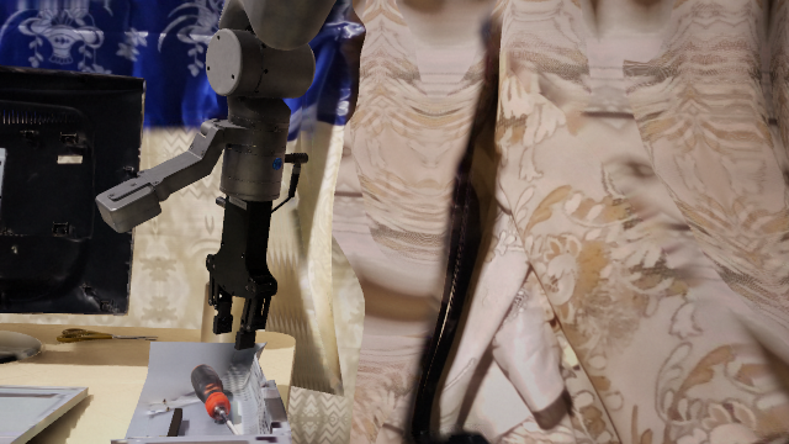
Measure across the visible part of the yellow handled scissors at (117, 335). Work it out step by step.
Real span ≈ 13.0 cm
Endpoints: (58, 335), (157, 335)
Span in pixels = 157 − 58 = 99 px
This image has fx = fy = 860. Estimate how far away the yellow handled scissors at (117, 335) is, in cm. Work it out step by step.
Distance = focal length × real span ÷ span in pixels = 860 × 13.0 ÷ 99 = 112.9 cm
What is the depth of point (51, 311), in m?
1.022
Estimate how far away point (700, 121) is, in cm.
123.0
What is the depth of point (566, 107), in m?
1.286
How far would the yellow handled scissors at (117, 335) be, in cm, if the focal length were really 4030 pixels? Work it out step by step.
Distance = focal length × real span ÷ span in pixels = 4030 × 13.0 ÷ 99 = 529.2 cm
